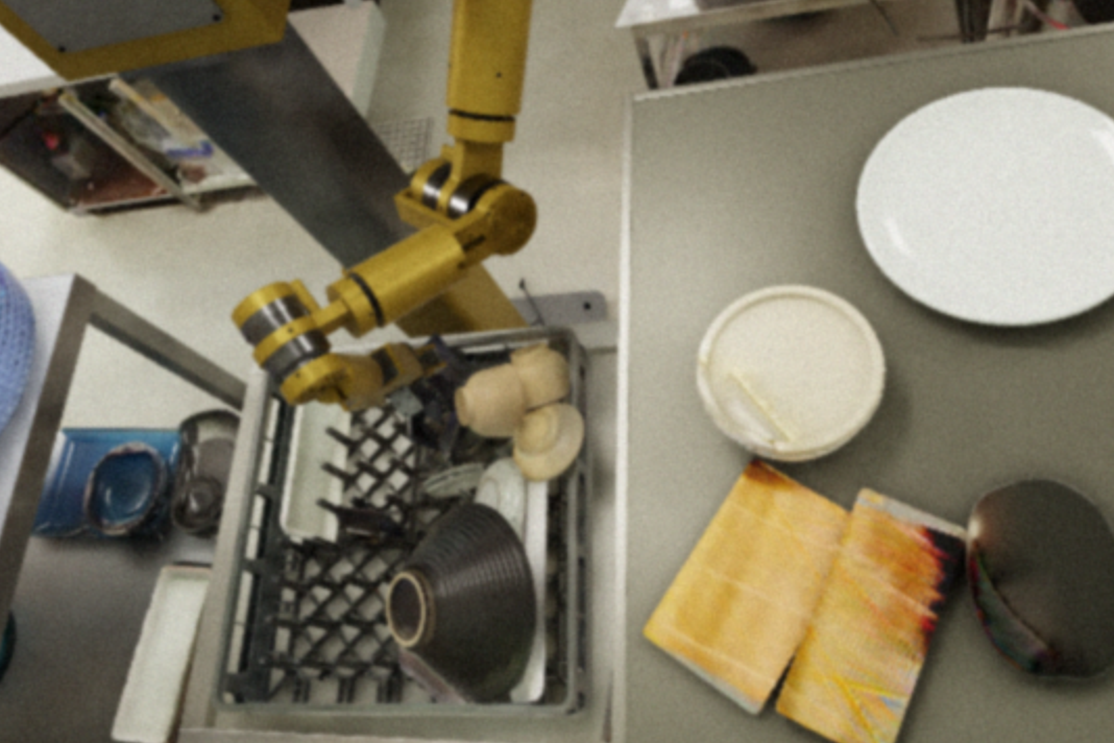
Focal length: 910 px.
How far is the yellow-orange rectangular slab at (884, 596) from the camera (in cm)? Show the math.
Real size ~ 15.6 cm
Edge pixels: (829, 738), (919, 509)
Size in pixels = sqrt((919 - 829)**2 + (738 - 509)**2) = 246 px
Distance from the camera = focal length * real size / size in pixels = 910 * 15.6 / 246 = 57.7 cm
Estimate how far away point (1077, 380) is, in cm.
62.5
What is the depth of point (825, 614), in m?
0.591
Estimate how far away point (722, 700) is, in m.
0.604
